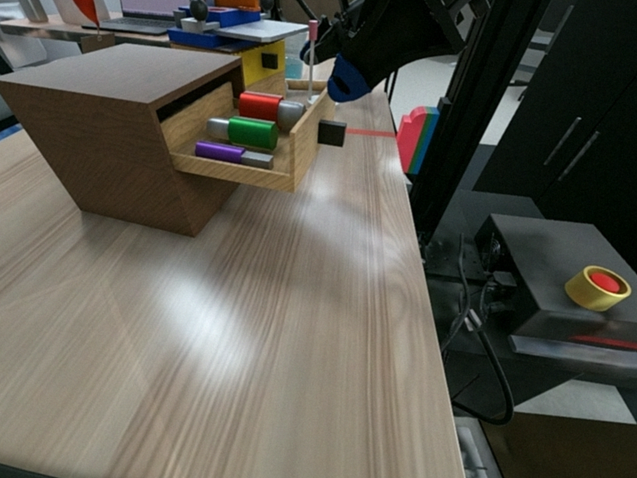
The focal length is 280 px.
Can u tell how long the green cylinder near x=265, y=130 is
6.6cm

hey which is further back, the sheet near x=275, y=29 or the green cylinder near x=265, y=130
the sheet

